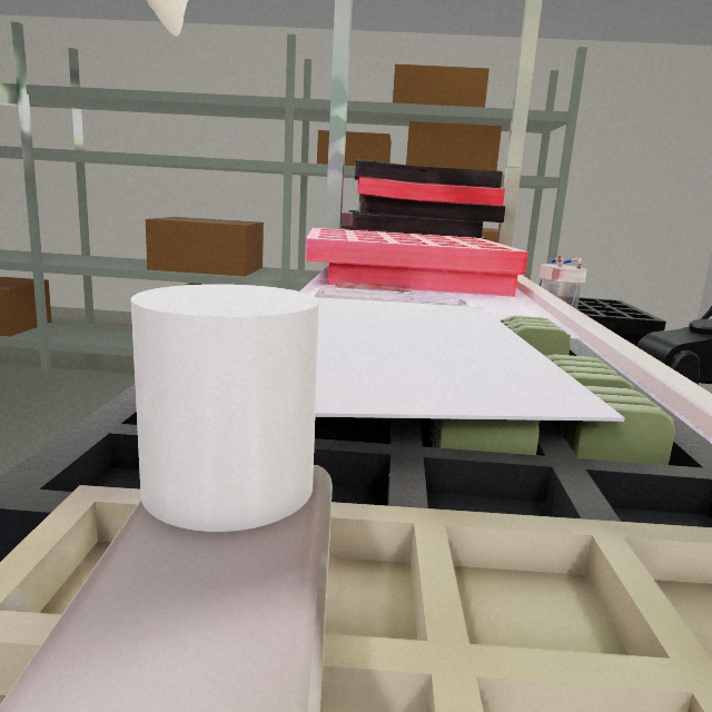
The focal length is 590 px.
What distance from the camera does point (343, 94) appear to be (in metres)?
1.504

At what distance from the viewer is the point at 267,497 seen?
136 millimetres

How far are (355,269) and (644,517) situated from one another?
0.818 metres

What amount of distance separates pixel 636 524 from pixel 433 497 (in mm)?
106

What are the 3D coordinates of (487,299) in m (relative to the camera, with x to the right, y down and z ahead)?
(0.225, -0.096, 1.001)

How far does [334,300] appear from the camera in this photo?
0.550m

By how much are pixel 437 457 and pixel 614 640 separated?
12.9 cm

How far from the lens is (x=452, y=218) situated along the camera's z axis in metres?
1.406

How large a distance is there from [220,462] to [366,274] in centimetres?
94.0

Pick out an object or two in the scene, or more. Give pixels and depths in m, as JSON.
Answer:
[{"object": "red trays", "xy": [391, 246], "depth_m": 1.026}, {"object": "red tray", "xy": [425, 282], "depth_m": 1.051}, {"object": "white sheet", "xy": [422, 355], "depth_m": 0.375}]

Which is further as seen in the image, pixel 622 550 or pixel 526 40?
pixel 526 40

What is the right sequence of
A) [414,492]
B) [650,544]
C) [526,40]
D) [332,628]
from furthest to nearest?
[526,40] > [414,492] > [650,544] > [332,628]

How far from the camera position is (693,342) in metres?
0.741

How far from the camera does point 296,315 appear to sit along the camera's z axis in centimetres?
13.0

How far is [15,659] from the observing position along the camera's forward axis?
5.25 inches

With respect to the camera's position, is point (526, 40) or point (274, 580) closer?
point (274, 580)

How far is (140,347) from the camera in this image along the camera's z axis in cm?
13.0

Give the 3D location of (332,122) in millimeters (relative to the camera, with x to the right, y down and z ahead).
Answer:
(-62, -606, 1524)
